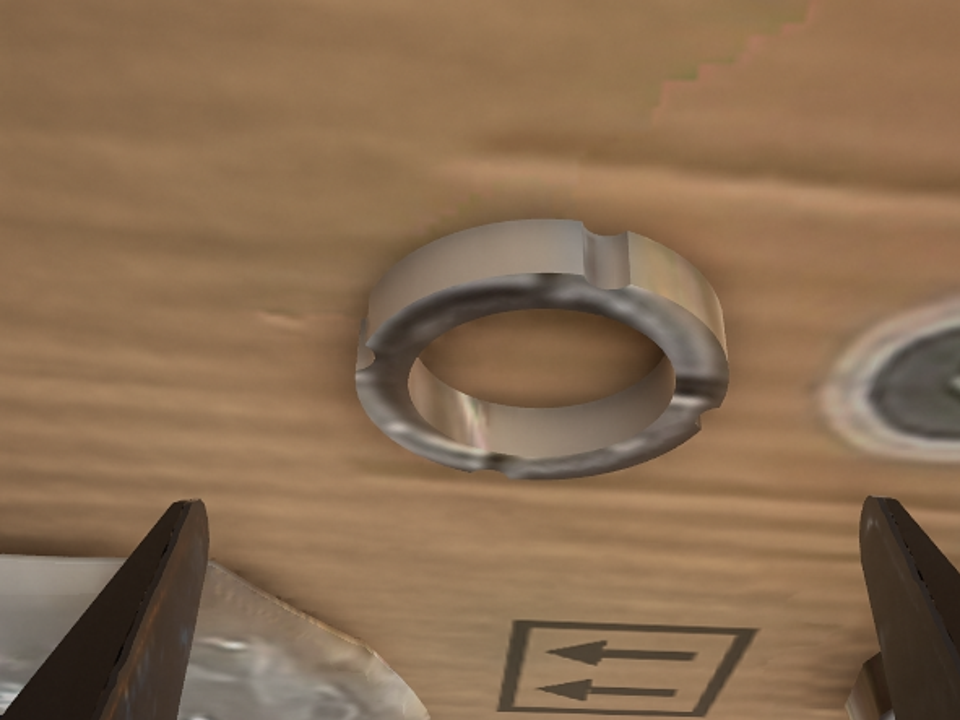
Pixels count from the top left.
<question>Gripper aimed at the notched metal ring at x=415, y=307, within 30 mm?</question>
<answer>yep</answer>
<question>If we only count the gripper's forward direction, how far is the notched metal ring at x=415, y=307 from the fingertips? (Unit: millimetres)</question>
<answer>around 10 mm</answer>
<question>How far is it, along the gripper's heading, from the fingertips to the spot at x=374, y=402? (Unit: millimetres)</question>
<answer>around 15 mm</answer>
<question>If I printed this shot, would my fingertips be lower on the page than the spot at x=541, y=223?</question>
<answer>yep</answer>
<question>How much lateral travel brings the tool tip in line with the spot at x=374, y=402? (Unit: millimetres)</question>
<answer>17 mm to the left</answer>
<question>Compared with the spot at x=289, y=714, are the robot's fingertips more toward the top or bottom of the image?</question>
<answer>top</answer>
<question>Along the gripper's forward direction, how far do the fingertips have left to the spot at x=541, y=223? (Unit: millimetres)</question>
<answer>around 14 mm</answer>
